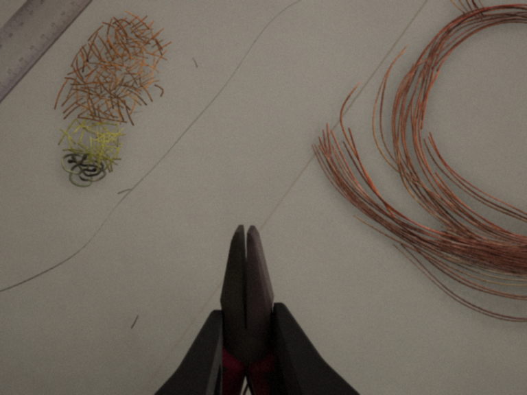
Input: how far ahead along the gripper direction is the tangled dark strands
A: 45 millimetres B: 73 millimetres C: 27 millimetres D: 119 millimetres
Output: D
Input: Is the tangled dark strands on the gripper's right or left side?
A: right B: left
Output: B
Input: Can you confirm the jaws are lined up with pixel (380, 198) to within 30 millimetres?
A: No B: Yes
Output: A
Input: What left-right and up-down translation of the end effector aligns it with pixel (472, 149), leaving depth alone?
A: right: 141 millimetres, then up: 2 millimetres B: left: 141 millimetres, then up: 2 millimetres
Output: A
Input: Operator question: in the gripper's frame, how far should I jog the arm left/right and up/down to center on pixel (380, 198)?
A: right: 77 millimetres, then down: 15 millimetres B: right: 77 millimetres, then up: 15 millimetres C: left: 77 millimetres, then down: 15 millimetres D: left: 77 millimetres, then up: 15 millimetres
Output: A
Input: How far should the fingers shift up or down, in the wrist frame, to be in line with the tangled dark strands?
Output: up: 6 millimetres
